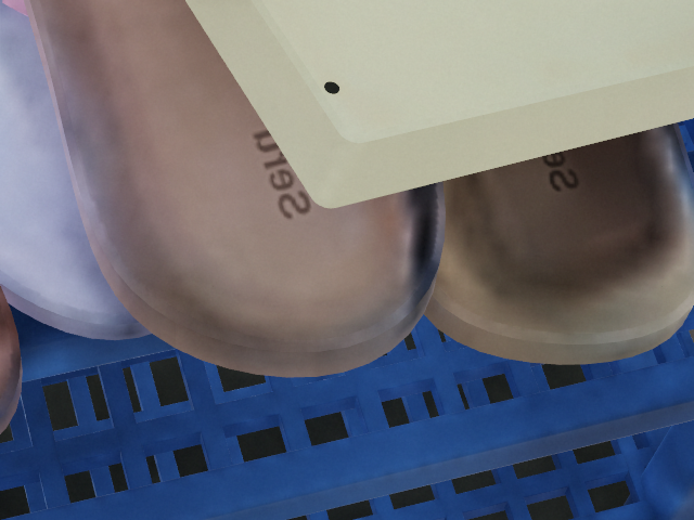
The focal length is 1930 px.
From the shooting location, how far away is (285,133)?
37.3 centimetres

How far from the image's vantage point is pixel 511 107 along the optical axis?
374 mm

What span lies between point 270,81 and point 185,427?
0.25m

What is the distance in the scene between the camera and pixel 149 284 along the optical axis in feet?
1.39

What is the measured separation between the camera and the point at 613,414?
61.9 centimetres

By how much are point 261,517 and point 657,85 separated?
0.25m

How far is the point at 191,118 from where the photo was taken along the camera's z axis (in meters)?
0.44

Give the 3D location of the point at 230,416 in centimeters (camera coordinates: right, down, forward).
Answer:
(-3.7, 4.9, 60.6)

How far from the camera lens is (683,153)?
0.48 metres

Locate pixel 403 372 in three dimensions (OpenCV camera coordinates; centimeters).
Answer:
(1.8, 3.6, 62.0)

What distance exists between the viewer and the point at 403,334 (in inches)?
17.21

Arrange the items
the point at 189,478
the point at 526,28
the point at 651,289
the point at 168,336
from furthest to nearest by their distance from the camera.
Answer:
the point at 189,478, the point at 651,289, the point at 168,336, the point at 526,28

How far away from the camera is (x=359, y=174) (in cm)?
36.5

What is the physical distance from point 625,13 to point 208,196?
0.10 metres

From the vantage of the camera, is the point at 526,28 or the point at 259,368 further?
the point at 259,368

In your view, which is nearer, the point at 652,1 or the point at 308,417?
the point at 652,1

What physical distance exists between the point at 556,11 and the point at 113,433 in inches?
10.13

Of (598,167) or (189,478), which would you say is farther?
(189,478)

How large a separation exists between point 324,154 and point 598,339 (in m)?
0.12

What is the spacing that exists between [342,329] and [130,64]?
0.08 m

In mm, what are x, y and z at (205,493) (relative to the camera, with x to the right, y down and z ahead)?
(-43, 72, 592)

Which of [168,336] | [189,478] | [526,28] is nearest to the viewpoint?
[526,28]

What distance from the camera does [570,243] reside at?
46.6 cm
